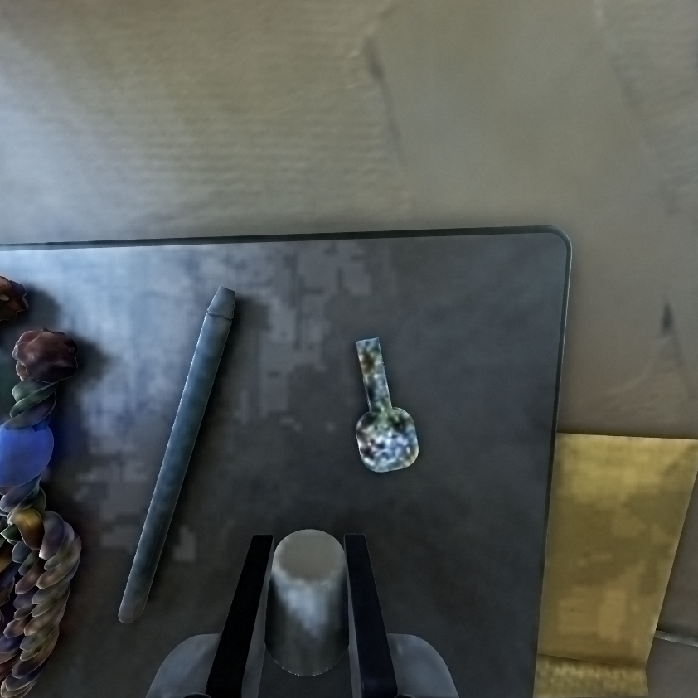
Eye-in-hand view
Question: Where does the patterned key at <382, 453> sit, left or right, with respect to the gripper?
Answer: Right.

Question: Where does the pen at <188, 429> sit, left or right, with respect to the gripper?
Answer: Left.

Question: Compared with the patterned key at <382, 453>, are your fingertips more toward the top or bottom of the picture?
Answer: The fingertips are closer to the bottom edge than the patterned key at <382, 453>.

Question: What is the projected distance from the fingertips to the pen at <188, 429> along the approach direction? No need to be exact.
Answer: Around 1 centimetre.

